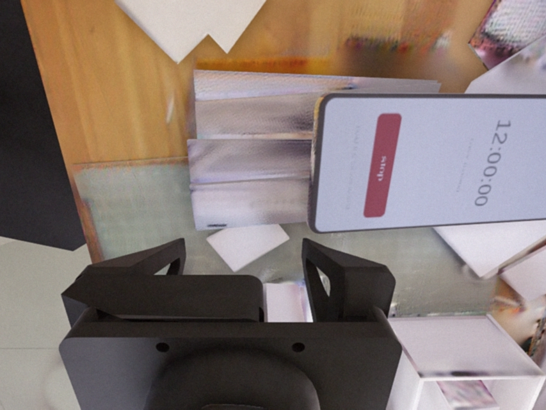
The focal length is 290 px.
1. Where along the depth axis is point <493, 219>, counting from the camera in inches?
7.3in.
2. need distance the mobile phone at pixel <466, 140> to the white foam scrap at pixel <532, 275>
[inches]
5.6in.
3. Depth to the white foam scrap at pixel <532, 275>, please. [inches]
9.1in.
